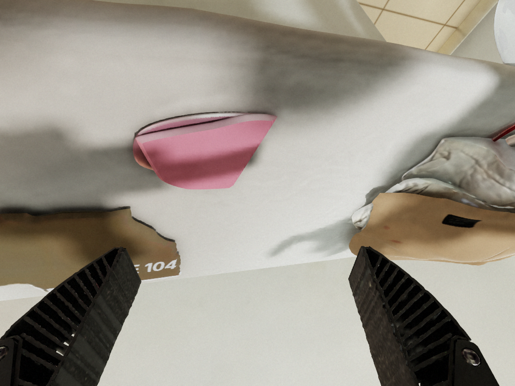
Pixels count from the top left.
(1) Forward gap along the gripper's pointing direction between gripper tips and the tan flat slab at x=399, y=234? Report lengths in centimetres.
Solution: 16.3 cm.
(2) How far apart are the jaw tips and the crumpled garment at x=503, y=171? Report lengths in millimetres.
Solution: 272 mm.
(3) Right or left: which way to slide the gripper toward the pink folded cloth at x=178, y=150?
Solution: Left.
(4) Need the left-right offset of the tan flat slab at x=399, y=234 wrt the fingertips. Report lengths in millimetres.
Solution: Right by 205 mm.
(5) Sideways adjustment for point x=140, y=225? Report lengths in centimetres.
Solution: Left by 11.9 cm.
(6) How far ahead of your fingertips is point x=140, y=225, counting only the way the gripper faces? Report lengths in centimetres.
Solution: 9.9 cm.
